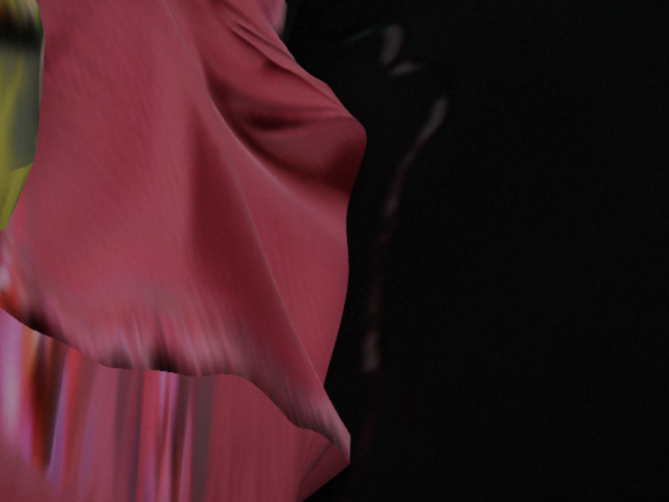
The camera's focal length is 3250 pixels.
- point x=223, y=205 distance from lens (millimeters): 861
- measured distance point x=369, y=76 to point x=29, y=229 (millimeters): 256
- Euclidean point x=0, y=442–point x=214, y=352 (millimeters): 65
